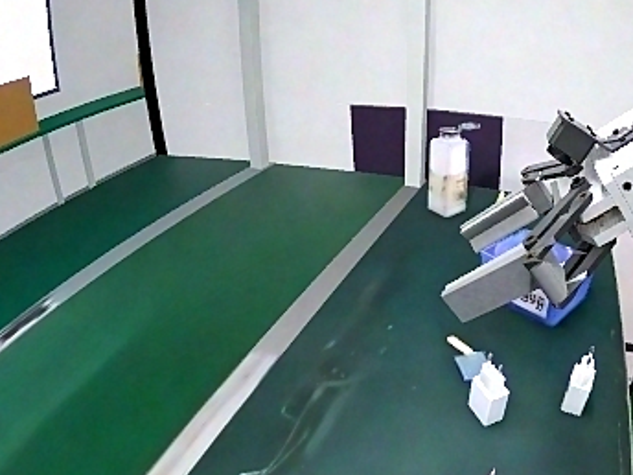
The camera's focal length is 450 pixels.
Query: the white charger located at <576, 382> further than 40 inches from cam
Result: no
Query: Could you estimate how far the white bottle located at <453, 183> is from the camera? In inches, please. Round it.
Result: ~34 inches
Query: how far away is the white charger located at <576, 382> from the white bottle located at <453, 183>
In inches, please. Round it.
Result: ~20 inches
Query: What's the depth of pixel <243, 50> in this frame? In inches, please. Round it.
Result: ~43 inches
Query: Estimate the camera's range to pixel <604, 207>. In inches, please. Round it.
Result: ~8 inches
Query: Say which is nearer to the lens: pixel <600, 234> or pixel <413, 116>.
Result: pixel <600, 234>
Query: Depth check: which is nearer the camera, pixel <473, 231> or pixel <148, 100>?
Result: pixel <473, 231>
